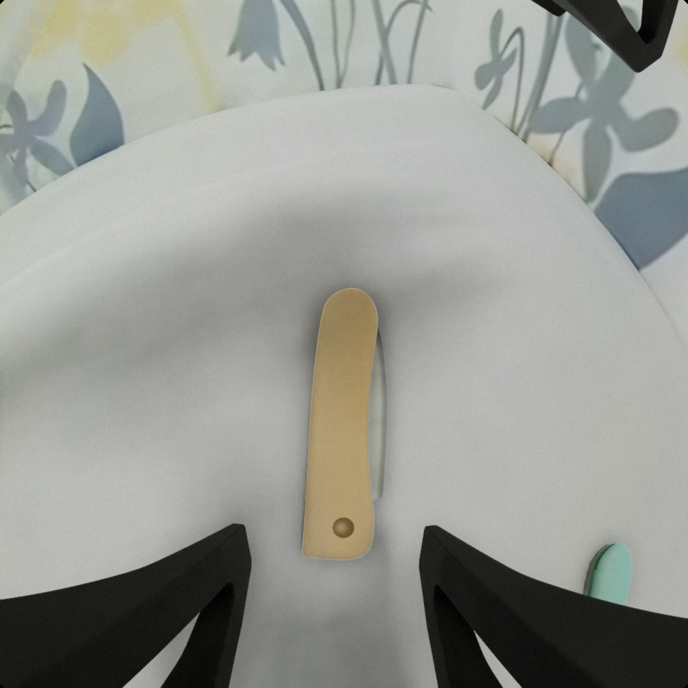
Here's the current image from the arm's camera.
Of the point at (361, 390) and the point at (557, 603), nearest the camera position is the point at (557, 603).
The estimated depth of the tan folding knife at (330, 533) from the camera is 0.092 m.
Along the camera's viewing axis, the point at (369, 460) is 0.106 m out.
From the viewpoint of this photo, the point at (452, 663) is 0.040 m away.
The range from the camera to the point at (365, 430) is 0.108 m.
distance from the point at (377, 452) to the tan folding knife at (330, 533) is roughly 0.031 m
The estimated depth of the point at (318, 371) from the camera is 0.116 m.
